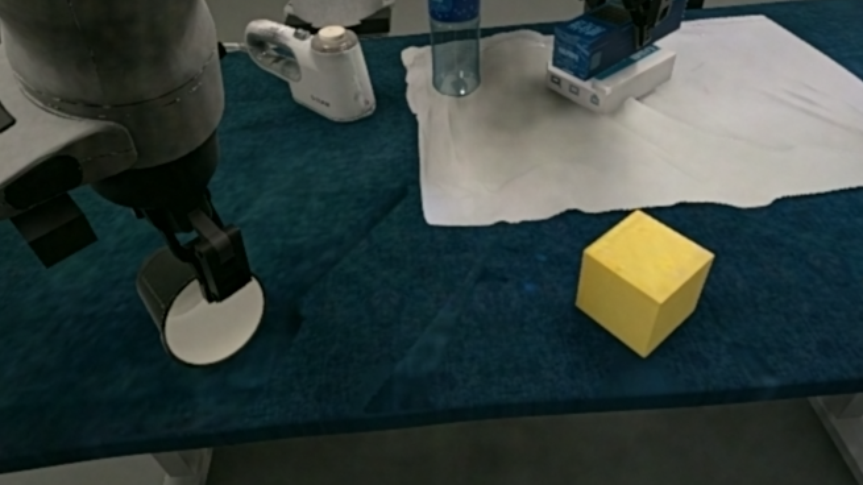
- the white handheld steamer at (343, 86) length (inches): 7.6
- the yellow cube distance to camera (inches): 17.2
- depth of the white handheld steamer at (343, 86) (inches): 28.0
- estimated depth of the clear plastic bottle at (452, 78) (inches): 28.9
